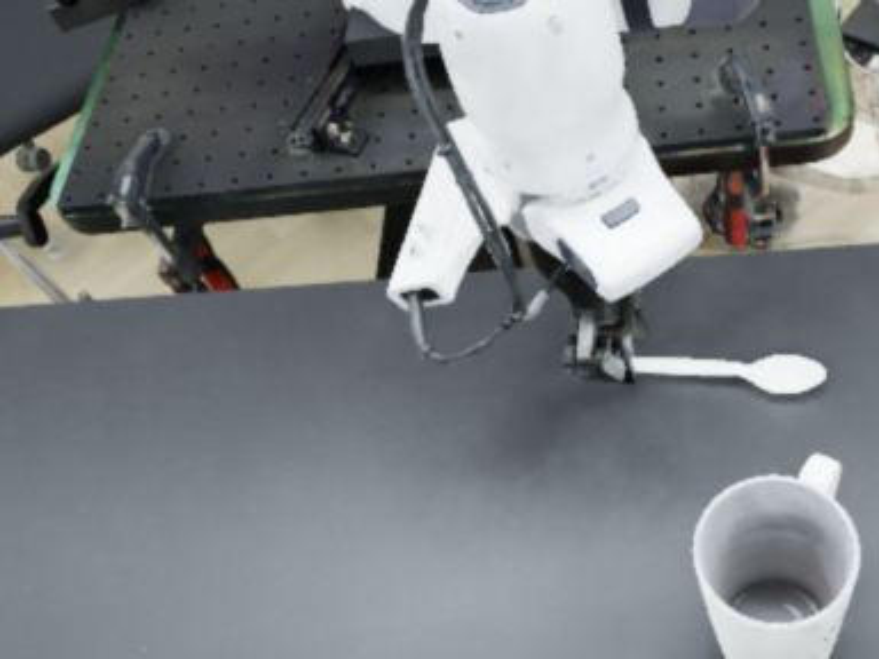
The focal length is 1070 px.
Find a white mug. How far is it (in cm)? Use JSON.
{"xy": [790, 580], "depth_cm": 66.4}
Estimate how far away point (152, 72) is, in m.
1.002
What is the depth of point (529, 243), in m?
0.632
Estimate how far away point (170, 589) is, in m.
0.734
